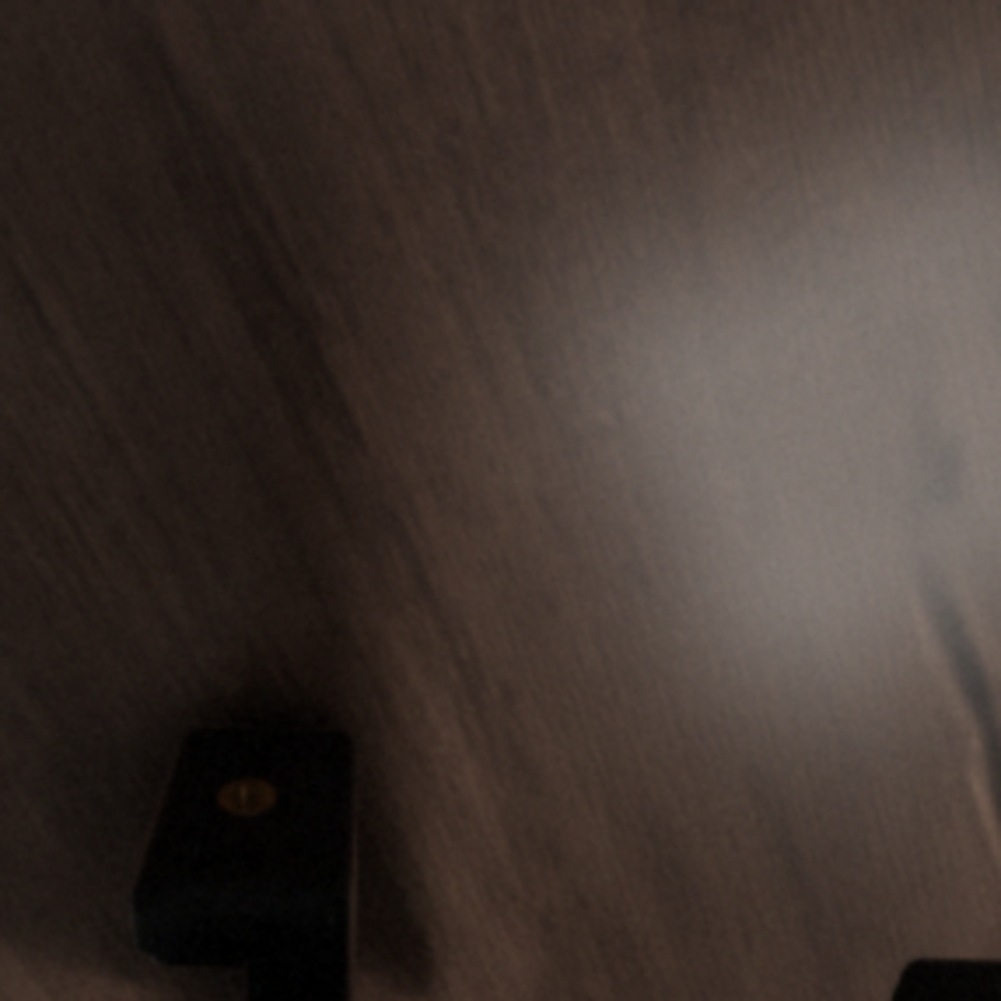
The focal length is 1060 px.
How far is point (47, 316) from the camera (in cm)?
12.8
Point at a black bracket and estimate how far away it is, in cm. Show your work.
Pixel: (267, 848)
Opposite edges: (140, 866), (357, 866)
Apparent span = 357 - 140 = 217 px
True span ≈ 2.4 cm
Depth = focal length × true span / apparent span = 1060 × 2.4 / 217 = 11.7 cm
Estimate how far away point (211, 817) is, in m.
0.13
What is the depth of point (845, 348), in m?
0.13
